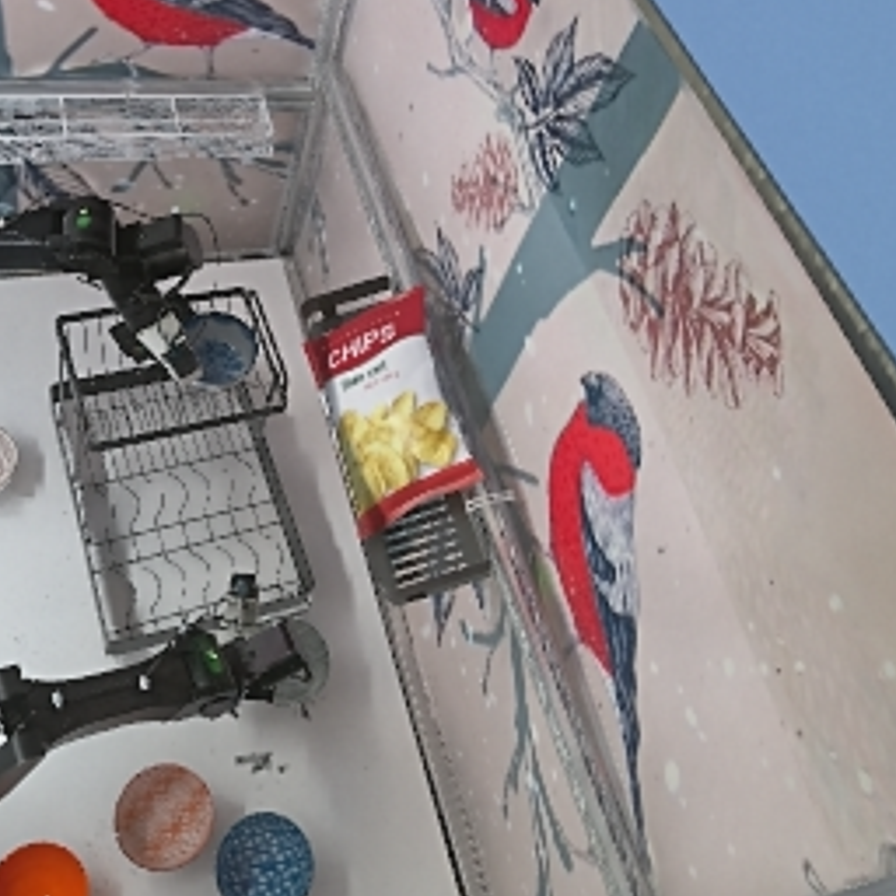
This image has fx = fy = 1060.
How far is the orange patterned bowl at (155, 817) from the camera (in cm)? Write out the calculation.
Real size ≈ 11.6 cm
Opposite edges: (129, 784), (199, 853)
Apparent size = sqrt((199 - 129)^2 + (853 - 784)^2) = 98 px
Distance = focal length * real size / apparent size = 1060 * 11.6 / 98 = 125.5 cm
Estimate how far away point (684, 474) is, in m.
0.914
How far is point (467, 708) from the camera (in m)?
1.392
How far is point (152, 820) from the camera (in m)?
1.282
